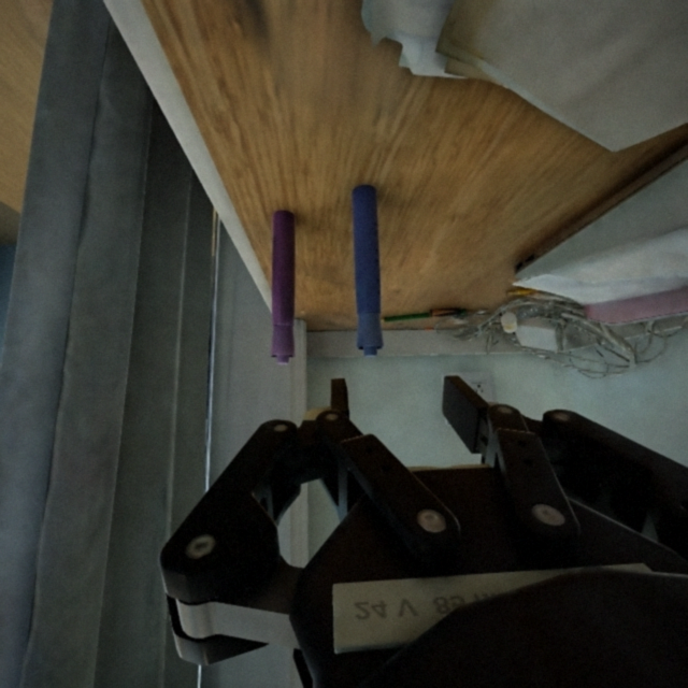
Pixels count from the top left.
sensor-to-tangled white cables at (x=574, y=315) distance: 46.6 cm.
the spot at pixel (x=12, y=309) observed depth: 31.9 cm.
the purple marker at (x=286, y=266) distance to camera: 24.7 cm.
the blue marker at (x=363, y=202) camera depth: 22.4 cm.
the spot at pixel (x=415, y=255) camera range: 34.3 cm.
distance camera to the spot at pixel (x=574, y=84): 14.9 cm.
